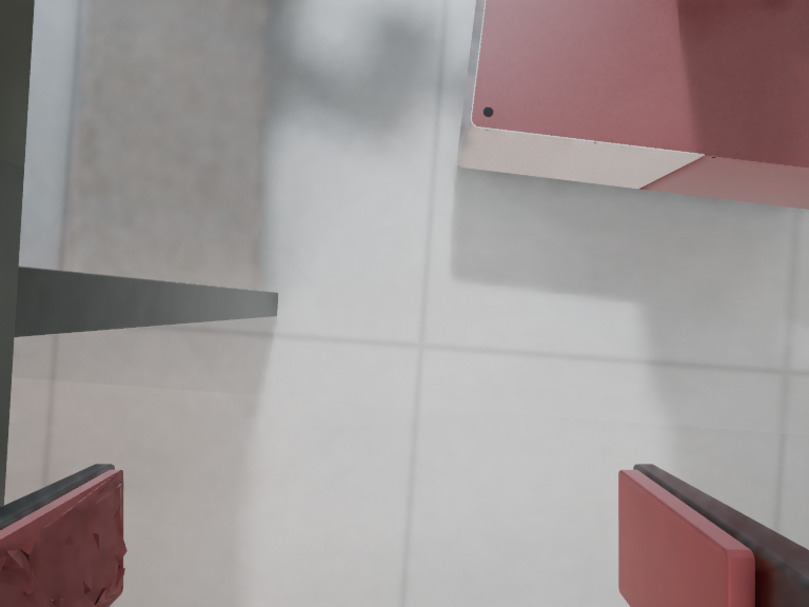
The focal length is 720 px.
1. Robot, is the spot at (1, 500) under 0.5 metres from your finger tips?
Yes
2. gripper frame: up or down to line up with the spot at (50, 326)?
up
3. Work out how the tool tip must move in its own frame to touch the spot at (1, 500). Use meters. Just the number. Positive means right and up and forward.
(-0.143, -0.033, +0.141)
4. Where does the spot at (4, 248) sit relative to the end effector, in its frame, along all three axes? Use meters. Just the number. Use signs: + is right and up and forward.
(-0.138, +0.059, +0.133)
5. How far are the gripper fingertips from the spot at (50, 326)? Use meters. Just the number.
0.371
